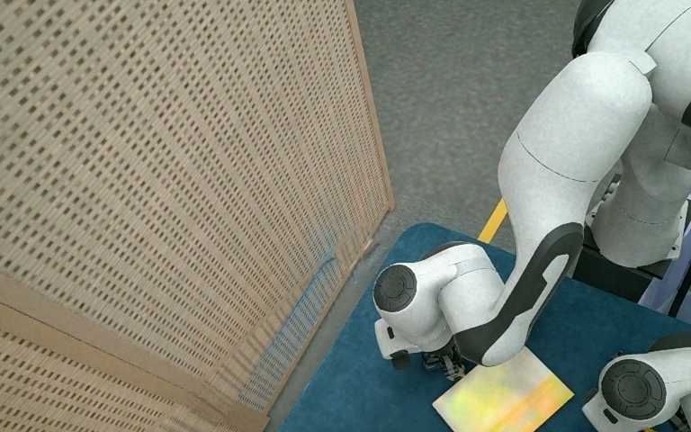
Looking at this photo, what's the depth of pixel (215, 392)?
137.9 cm
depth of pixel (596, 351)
98.9 cm
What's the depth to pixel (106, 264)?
91.4 cm
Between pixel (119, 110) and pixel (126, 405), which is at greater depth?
Pixel (126, 405)
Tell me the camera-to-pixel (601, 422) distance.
75.8 cm
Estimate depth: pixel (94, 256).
88.4 cm
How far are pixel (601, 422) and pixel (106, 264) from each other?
82.8 cm
